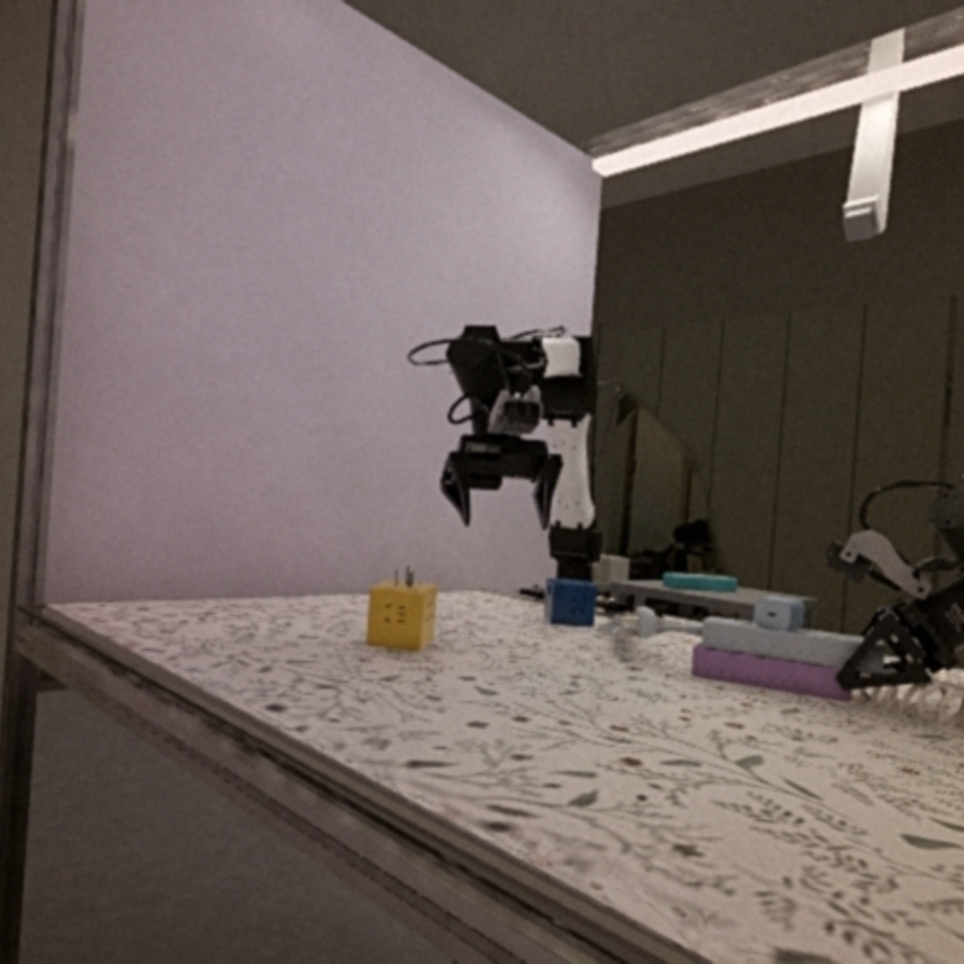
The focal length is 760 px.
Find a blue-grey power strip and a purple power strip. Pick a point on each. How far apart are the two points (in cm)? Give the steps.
Blue-grey power strip: at (802, 643), depth ~ 74.2 cm
Purple power strip: at (760, 667), depth ~ 75.4 cm
Offset in the image plane ~ 4.6 cm
Depth offset = 75.4 - 74.2 = 1.2 cm
Distance = sqrt(offset in the image plane**2 + depth offset**2) = sqrt(4.6**2 + 1.2**2) = 4.8 cm
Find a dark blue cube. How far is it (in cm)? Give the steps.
Pixel: (561, 593)
Edges: (544, 602), (596, 602)
Size in the image = 596 - 544 = 52 px
Actual size ~ 7.3 cm
Distance from the camera = focal length * actual size / size in the image = 760 * 7.3 / 52 = 106.7 cm
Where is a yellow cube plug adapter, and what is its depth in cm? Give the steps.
Pixel: (396, 613)
Edges: (399, 648), (404, 580)
Size in the image = sqrt((404 - 399)**2 + (648 - 580)**2) = 68 px
Actual size ~ 7.3 cm
Distance from the camera = focal length * actual size / size in the image = 760 * 7.3 / 68 = 81.6 cm
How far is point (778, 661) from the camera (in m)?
0.748
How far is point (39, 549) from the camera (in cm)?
90.3
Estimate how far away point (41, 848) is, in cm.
182.0
